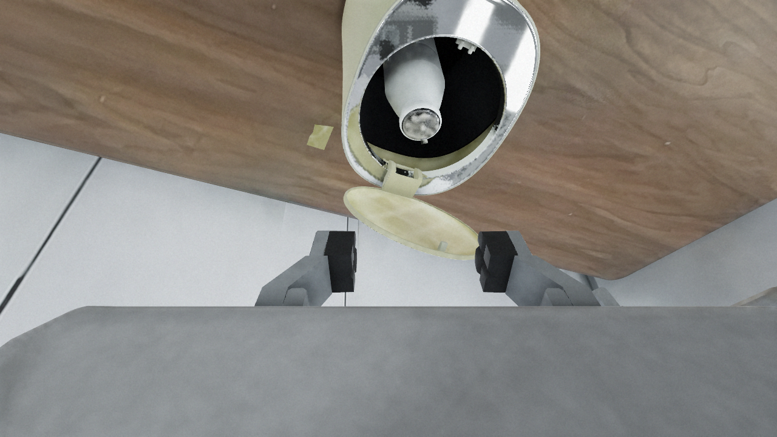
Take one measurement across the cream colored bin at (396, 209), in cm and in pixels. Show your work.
Actual span ≈ 12.4 cm
Edge pixels: (341, 129), (510, 130)
Span in the image = sqrt((510 - 341)^2 + (130 - 129)^2) = 169 px
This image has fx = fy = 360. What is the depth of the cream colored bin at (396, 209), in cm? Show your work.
Distance = focal length * actual span / span in the image = 360 * 12.4 / 169 = 26.4 cm
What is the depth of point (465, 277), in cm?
73.9
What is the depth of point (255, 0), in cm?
32.3
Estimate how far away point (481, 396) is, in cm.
7.2
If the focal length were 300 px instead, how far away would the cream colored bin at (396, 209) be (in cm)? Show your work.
Distance = focal length * actual span / span in the image = 300 * 12.4 / 169 = 22.0 cm
